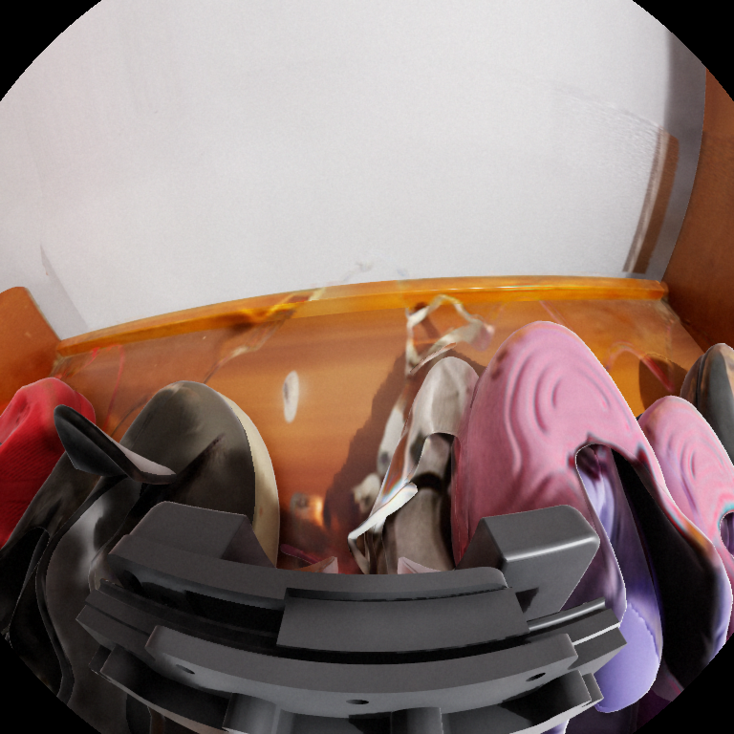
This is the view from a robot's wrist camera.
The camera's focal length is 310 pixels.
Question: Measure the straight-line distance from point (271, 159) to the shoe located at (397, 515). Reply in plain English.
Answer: roughly 355 mm

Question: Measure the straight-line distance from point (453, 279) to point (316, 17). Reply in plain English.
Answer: roughly 327 mm

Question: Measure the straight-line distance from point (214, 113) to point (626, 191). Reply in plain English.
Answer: roughly 533 mm

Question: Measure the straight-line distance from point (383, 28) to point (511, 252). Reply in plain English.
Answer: roughly 319 mm

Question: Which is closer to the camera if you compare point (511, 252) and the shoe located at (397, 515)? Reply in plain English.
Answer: The shoe located at (397, 515) is closest.

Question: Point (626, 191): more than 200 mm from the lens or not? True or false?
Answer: True

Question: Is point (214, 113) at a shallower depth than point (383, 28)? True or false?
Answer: False

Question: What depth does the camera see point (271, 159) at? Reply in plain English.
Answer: Roughly 279 mm from the viewpoint.

